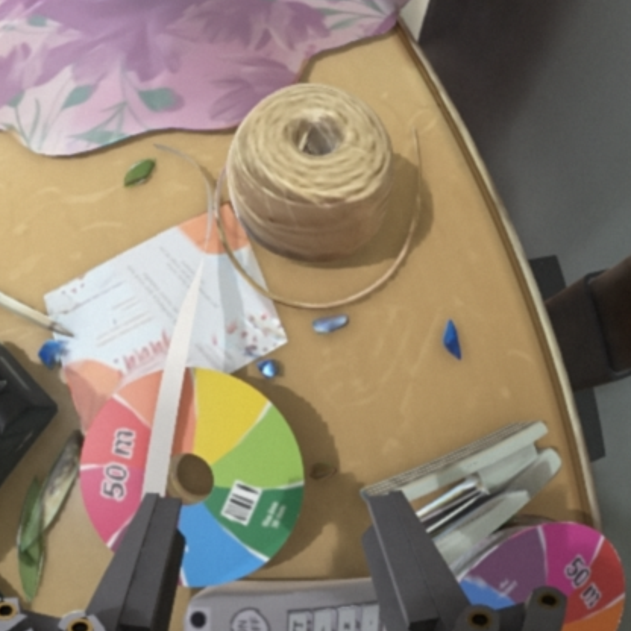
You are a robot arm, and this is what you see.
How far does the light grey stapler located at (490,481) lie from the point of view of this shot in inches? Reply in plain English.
The light grey stapler located at (490,481) appears at a camera distance of 9.5 in.
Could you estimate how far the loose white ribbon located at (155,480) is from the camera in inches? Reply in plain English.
In this image, the depth of the loose white ribbon located at (155,480) is roughly 8.4 in.
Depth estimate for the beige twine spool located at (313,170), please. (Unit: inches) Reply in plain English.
From the look of it, the beige twine spool located at (313,170) is 8.7 in from the camera.
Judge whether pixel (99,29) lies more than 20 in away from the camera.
no
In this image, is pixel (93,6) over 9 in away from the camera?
yes
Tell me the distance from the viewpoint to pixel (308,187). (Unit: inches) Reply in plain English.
The distance between the lens and pixel (308,187) is 8.6 in.
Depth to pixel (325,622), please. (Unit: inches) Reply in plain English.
Looking through the camera, pixel (325,622) is about 8.3 in away.
